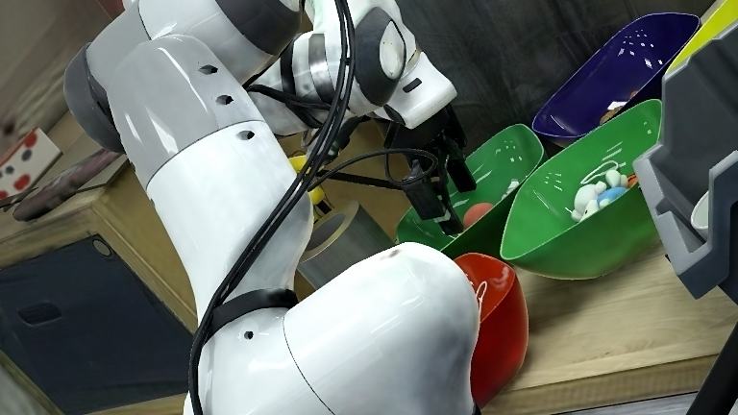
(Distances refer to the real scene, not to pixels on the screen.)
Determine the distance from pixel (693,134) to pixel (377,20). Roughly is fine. 0.4 m.
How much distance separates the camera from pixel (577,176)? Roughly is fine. 2.2 m.
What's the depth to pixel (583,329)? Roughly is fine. 2.0 m.
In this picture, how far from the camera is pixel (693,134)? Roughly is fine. 1.9 m.
